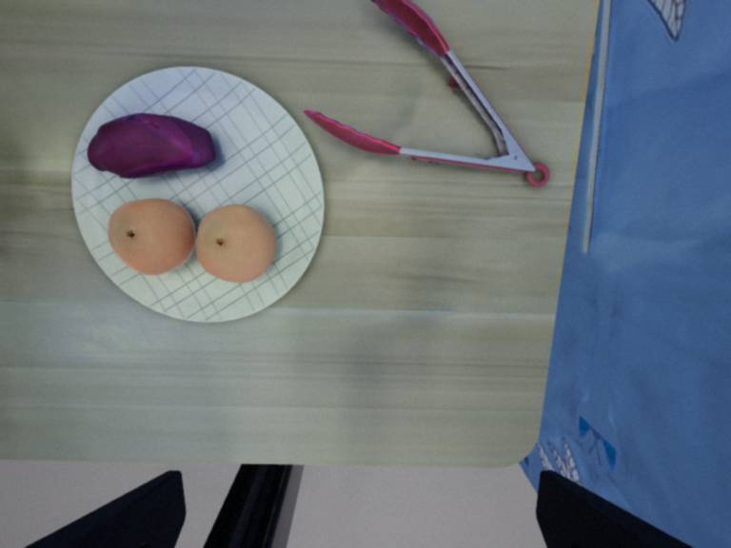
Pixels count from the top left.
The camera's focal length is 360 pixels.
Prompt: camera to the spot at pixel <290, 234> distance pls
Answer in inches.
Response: I'd say 14.7 inches.

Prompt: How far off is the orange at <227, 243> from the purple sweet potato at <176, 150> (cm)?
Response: I'd say 9.4 centimeters.

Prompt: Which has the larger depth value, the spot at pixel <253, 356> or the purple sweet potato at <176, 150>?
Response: That's the spot at pixel <253, 356>.

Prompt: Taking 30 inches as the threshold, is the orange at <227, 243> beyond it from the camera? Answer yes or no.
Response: No

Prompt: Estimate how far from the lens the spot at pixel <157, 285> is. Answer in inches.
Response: Its depth is about 15.0 inches.

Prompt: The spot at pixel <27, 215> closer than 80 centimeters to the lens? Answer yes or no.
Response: Yes

